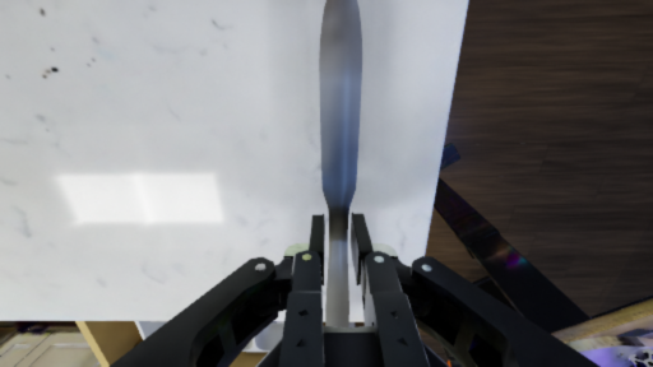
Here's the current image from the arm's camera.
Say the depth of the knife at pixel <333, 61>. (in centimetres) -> 11.2 centimetres
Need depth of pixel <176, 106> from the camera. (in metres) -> 0.147 metres
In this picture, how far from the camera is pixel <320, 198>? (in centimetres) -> 16.9 centimetres
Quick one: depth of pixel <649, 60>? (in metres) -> 0.933 metres
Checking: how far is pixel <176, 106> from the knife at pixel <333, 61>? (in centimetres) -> 10.0 centimetres
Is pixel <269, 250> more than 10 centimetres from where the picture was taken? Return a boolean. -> true
